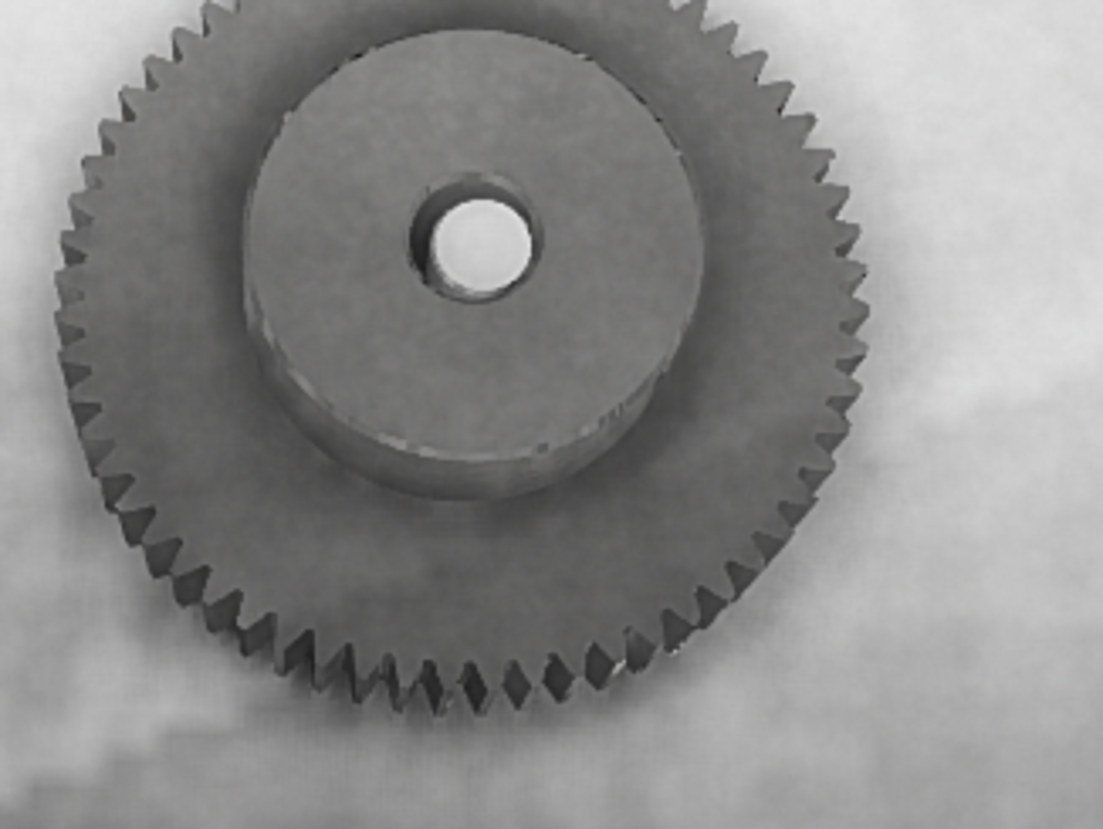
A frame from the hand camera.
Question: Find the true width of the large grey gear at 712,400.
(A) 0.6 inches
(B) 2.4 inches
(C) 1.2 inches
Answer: B

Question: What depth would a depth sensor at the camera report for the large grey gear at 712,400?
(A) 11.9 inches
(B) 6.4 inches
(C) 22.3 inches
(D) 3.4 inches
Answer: B

